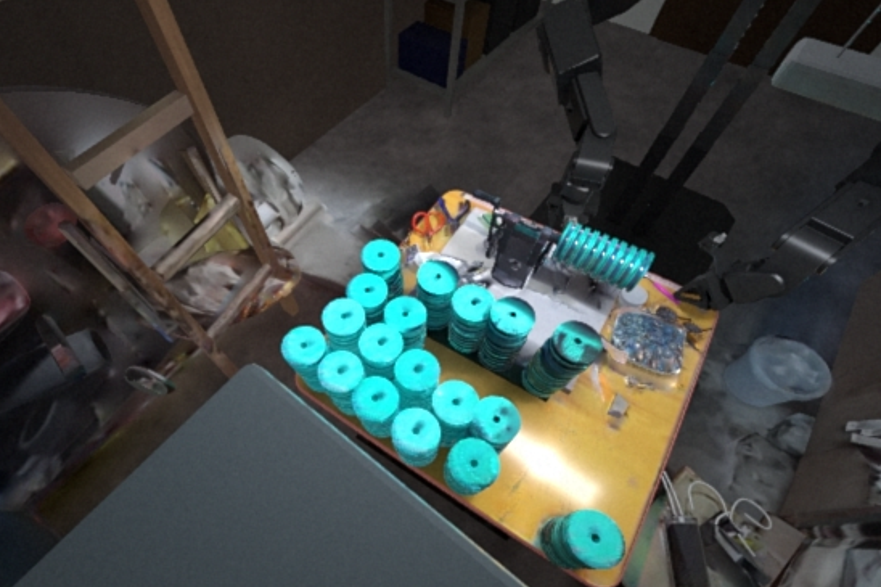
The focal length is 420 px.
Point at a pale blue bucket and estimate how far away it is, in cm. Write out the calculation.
Location: (785, 369)
Endpoints: (772, 334), (781, 402)
Size in pixels = sqrt((781 - 772)^2 + (402 - 334)^2) = 69 px
Actual size ≈ 22.2 cm
Depth = focal length * actual size / size in pixels = 420 * 22.2 / 69 = 135.1 cm
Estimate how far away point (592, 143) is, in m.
0.802
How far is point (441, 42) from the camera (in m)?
2.085
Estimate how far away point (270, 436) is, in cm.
44.3
